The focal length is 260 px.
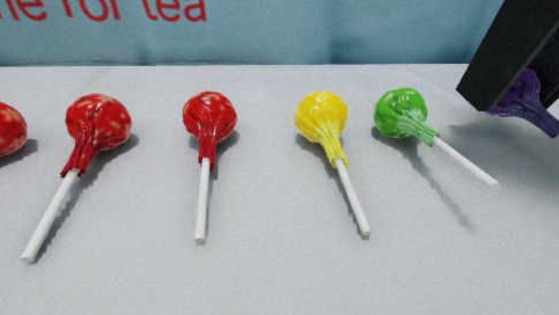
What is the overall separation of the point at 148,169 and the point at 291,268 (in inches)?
3.03

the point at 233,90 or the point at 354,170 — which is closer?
the point at 354,170

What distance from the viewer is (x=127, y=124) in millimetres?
124

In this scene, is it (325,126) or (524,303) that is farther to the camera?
(325,126)

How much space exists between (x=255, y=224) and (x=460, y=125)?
14.2 cm

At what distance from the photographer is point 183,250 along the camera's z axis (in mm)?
84

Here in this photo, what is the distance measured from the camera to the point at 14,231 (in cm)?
8.8

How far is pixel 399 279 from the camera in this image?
3.11 inches

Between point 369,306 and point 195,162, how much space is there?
8.9cm

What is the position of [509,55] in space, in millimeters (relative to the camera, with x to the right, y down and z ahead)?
(100, -45, 114)

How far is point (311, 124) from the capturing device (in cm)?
12.3

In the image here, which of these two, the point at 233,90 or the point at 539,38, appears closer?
the point at 539,38

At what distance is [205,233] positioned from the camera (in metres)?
0.090

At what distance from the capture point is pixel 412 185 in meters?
0.114

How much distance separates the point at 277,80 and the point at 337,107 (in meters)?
0.102

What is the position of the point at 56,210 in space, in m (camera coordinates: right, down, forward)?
(-0.076, 0.018, 0.089)

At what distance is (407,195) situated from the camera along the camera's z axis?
0.357 ft
